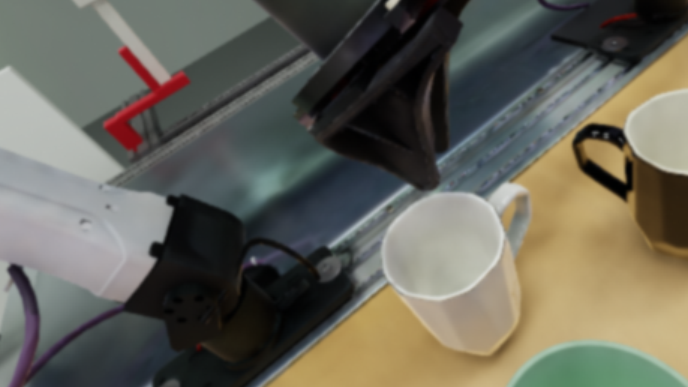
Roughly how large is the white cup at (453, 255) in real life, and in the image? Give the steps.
True size ≈ 10.7 cm
Edges: (442, 344), (461, 192)
Size in the image = √((461 - 442)² + (344 - 192)²) = 153 px
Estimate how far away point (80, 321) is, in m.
0.513
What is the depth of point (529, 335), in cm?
32.4
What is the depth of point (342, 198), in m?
0.511
